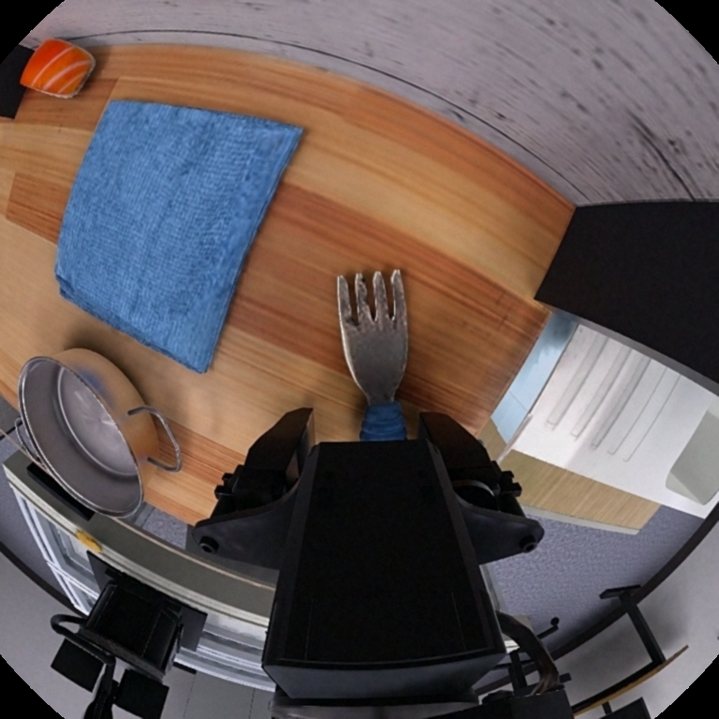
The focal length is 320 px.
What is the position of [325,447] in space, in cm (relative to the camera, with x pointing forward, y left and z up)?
(6.2, 0.7, -1.7)

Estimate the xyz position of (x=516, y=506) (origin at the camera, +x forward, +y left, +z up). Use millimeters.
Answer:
(83, -48, -45)

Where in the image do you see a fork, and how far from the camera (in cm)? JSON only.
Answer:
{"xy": [384, 360], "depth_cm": 12.4}

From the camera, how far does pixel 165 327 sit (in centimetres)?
11.8

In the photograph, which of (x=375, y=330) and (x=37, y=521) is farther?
(x=37, y=521)

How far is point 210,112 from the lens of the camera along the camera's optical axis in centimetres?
8.8

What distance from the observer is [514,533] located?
7.2cm

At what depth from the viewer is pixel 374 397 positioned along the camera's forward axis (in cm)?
12.7

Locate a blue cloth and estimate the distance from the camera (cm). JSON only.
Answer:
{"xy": [127, 266], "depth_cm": 10.8}

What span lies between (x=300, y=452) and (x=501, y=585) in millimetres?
1473

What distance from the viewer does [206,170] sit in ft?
0.317

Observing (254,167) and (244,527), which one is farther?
(254,167)

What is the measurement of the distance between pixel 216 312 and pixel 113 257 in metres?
0.058

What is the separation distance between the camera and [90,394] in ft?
0.441

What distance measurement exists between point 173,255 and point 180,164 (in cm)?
3.7

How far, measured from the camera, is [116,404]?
4.47 inches

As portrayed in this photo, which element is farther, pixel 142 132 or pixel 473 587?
pixel 142 132

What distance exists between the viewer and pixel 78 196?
0.095 metres

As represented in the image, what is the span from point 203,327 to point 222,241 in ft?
0.115

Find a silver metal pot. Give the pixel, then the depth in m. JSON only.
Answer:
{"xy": [112, 419], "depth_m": 0.105}
